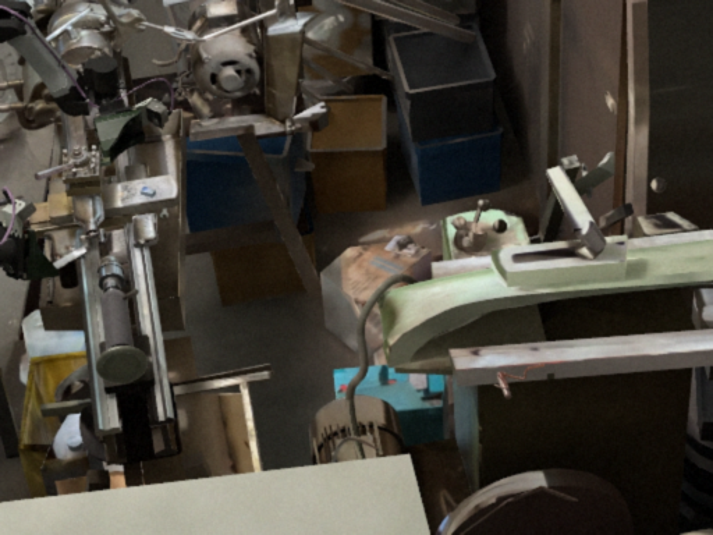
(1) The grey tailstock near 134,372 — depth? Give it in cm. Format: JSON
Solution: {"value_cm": 373}
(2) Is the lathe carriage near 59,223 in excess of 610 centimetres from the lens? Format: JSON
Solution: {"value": false}
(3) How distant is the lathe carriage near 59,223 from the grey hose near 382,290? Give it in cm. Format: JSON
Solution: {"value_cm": 70}
